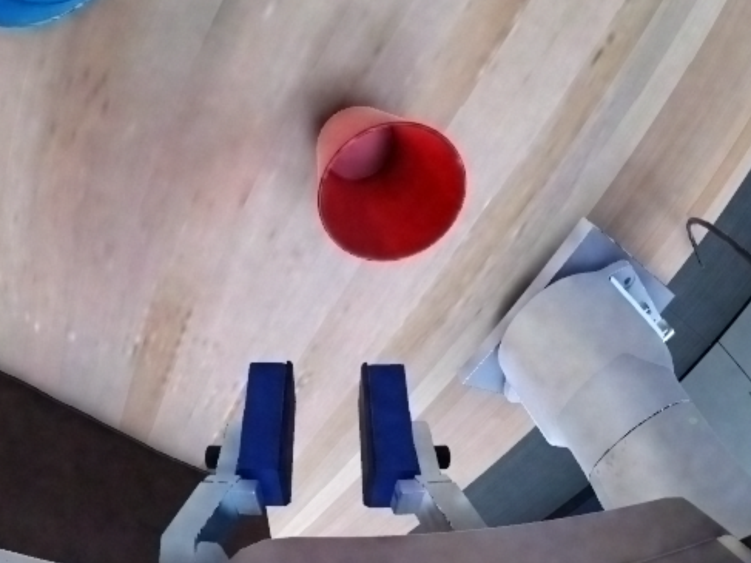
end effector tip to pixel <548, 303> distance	293 mm
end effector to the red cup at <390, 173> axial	189 mm
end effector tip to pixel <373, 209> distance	167 mm
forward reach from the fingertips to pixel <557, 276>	213 mm
